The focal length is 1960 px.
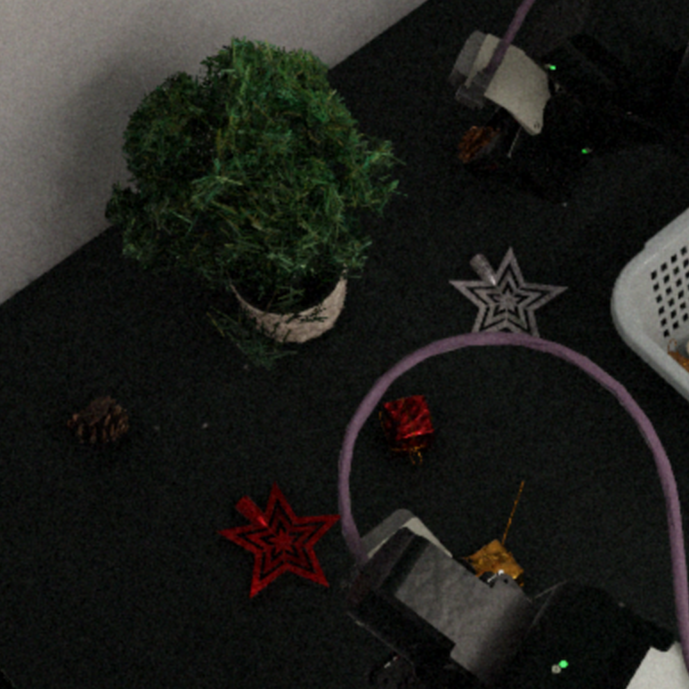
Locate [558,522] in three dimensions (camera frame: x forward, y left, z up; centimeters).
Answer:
(147.6, -16.0, -13.3)

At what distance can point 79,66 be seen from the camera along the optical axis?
1474 mm

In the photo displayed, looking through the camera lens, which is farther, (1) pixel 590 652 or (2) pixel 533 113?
(2) pixel 533 113

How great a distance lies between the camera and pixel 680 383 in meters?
1.404

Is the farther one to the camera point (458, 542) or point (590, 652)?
point (458, 542)

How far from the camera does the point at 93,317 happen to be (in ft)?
5.248

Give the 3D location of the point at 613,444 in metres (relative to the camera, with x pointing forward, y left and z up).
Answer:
(1.502, -0.206, -0.076)

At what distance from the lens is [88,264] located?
5.330 ft

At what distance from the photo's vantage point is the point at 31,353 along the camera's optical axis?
1.589 metres

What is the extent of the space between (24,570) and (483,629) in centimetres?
56.4

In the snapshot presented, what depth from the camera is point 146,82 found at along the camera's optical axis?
154.5 cm

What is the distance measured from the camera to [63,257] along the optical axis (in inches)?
64.46

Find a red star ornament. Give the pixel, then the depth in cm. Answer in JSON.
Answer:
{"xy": [264, 520], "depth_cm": 148.9}

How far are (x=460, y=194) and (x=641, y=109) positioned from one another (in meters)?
0.247

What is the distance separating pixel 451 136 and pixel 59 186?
1.093ft

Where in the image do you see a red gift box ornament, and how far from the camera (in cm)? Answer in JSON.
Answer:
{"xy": [397, 417], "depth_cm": 149.1}

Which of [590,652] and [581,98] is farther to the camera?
[581,98]

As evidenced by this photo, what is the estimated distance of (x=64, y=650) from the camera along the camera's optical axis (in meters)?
1.465

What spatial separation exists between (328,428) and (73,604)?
235mm
